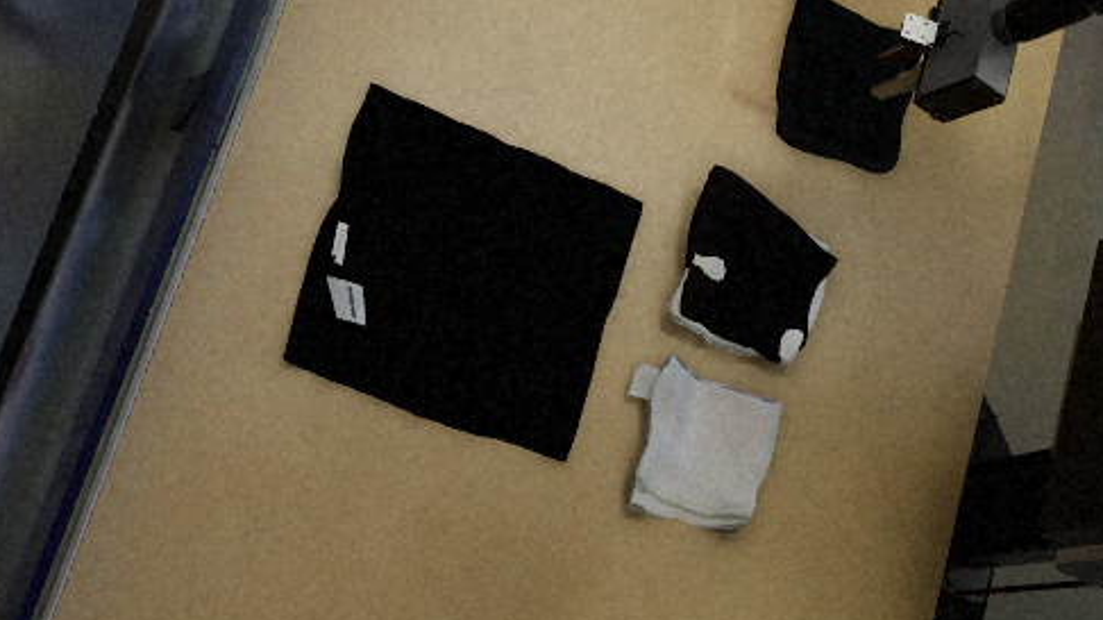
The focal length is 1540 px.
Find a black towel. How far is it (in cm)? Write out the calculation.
Position in the image: (489, 255)
Edge pixels: (320, 226), (605, 317)
Size in the image = sqrt((605 - 320)^2 + (317 - 226)^2) = 299 px
Actual size ≈ 30.8 cm
Depth = focal length * actual size / size in the image = 1540 * 30.8 / 299 = 158.6 cm
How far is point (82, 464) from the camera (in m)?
1.027
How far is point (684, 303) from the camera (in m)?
1.639
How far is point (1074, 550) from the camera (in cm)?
144.3
